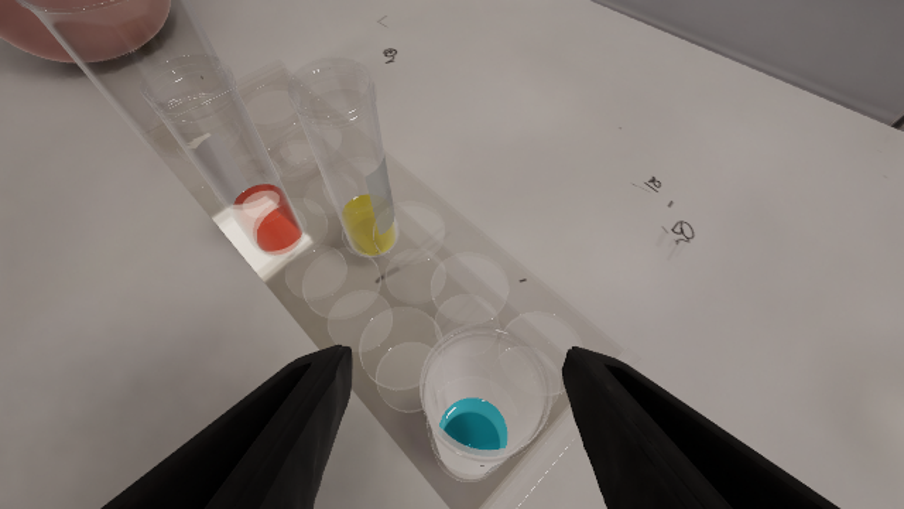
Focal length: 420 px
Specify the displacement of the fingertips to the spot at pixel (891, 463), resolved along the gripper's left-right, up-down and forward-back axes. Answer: 8.1 inches to the right; 4.0 inches down; 3.6 inches forward
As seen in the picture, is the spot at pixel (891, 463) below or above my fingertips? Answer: below
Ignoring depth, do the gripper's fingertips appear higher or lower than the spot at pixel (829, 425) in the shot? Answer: higher
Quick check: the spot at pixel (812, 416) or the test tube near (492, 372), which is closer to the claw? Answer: the test tube near (492, 372)
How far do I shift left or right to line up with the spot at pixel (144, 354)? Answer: 6.5 inches to the left
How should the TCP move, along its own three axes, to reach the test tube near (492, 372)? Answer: 0.4 inches to the right; 1.0 inches down; 1.7 inches forward
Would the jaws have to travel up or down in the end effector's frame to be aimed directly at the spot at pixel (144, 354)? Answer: down
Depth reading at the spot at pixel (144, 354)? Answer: 8.9 inches
